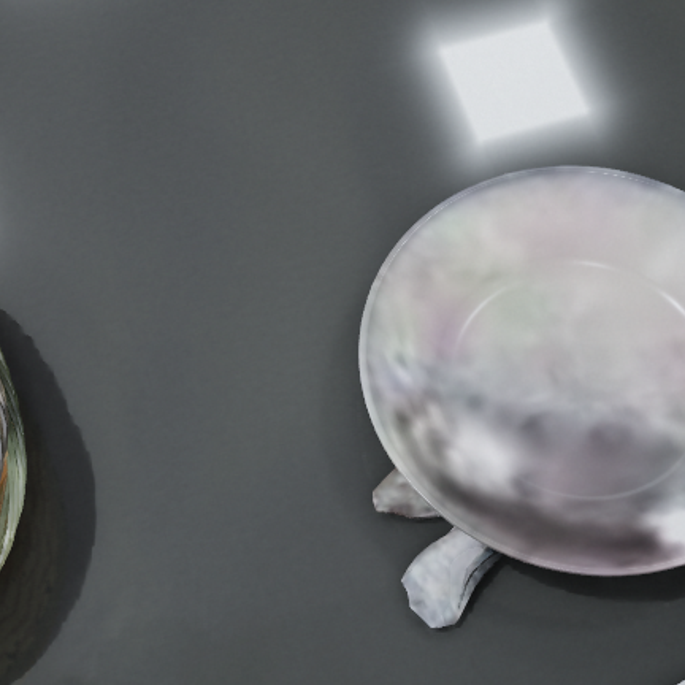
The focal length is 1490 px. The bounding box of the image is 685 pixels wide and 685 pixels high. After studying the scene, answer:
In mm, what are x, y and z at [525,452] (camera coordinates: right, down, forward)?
(86, 52, 699)

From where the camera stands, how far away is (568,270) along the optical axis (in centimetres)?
74.3

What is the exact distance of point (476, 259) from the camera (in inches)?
28.90

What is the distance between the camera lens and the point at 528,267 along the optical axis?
742 mm

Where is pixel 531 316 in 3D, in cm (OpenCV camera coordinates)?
(9.3, -1.3, 73.2)

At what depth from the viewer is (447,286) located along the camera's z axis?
2.387 ft

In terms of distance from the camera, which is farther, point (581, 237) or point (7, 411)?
point (581, 237)

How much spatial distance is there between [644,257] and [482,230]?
8.2cm

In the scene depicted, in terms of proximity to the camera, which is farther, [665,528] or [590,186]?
[590,186]

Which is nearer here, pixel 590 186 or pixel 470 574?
pixel 470 574

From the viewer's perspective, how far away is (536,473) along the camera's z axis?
2.276 ft

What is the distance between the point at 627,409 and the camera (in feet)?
2.32

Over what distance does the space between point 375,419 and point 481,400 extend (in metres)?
0.06

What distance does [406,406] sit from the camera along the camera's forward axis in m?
0.69

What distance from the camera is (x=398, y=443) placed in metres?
0.67

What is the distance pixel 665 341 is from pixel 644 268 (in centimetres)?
3.9

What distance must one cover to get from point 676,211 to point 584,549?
183 mm

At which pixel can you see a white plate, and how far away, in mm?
(577,384), 715 mm
